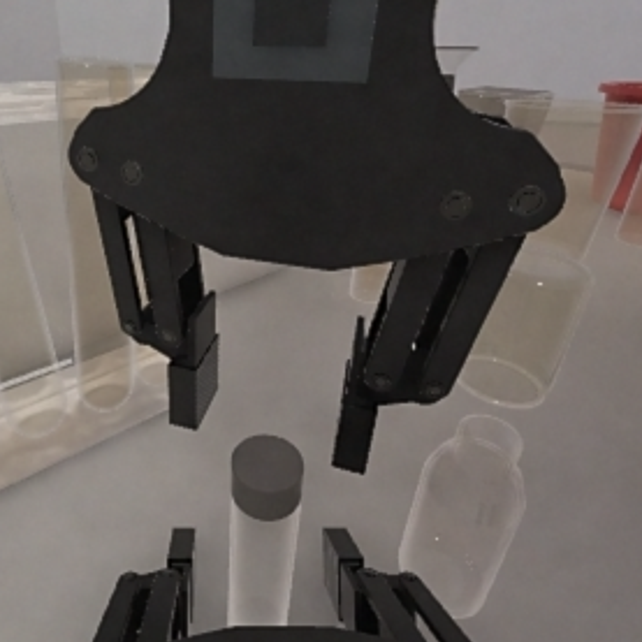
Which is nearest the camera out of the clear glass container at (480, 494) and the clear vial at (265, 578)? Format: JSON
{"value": "clear vial"}
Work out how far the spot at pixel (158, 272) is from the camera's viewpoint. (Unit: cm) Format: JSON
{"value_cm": 9.9}
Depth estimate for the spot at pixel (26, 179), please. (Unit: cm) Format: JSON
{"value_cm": 22.1}
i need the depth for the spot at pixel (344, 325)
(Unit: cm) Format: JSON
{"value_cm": 36.5}
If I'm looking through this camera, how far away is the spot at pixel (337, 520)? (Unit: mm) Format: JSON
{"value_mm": 224}
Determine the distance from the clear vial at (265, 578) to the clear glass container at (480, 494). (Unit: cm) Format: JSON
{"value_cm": 7.3}
